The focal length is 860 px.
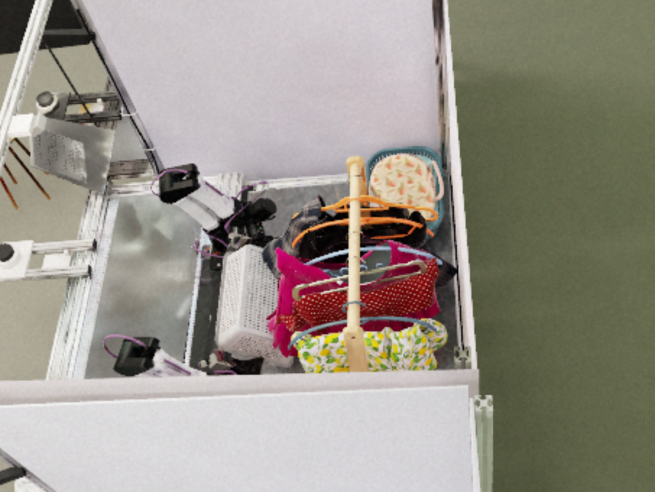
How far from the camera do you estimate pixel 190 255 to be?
115.16 inches

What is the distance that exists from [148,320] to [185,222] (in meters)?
0.40

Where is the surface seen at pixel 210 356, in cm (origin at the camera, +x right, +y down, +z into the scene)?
(-34.1, 32.2, 247.9)

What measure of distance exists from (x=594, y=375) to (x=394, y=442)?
5.811 feet

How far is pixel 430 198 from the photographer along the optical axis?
9.152 ft

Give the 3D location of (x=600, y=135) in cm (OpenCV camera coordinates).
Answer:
(123.1, -49.8, 390.8)

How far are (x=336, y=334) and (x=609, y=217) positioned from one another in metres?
1.90

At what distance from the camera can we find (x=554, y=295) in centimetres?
349.1

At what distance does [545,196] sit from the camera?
3770 mm

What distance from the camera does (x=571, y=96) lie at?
4.06 meters

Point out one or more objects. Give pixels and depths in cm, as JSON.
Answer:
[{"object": "teal plastic basket", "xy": [395, 151], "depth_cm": 293.8}, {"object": "light grey plastic basket", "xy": [233, 330], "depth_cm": 247.9}, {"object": "wooden clothes rack", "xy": [353, 333], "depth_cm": 200.3}]

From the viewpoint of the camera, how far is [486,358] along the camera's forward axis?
11.101 ft

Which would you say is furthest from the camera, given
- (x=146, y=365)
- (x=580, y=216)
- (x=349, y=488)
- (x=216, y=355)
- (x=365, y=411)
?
(x=580, y=216)

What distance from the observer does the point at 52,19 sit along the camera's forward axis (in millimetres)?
2563

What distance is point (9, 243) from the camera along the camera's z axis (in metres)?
3.03

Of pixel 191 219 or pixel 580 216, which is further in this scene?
pixel 580 216

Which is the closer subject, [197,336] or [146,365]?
[146,365]

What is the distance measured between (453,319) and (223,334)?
27.78 inches
